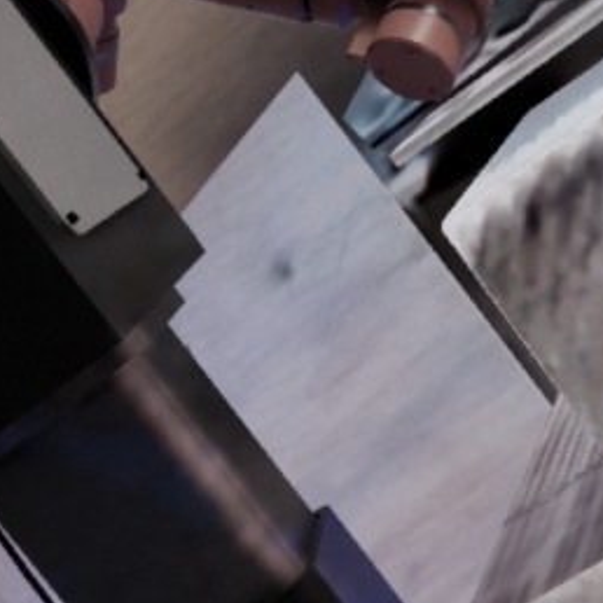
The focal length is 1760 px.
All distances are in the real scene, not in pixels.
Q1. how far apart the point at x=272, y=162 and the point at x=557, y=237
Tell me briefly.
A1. 1.89 m or so.

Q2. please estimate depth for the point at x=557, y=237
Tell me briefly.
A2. Looks like 0.29 m.

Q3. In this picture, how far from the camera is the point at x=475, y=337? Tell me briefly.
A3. Roughly 2.06 m from the viewpoint.

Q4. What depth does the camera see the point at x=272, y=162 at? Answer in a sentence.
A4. That's 2.17 m.

